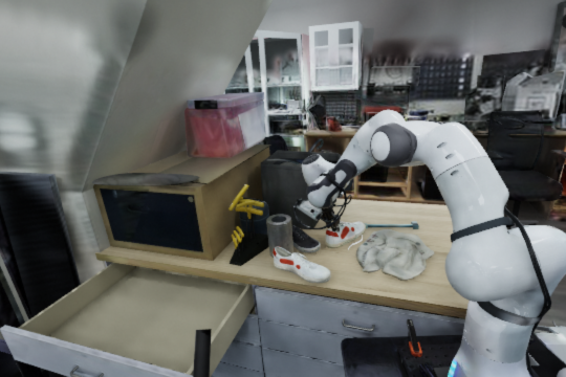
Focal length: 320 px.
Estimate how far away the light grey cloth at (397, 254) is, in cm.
119.5
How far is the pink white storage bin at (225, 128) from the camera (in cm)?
153.5
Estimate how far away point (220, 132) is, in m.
1.506
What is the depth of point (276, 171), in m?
1.460
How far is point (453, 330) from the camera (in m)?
0.991
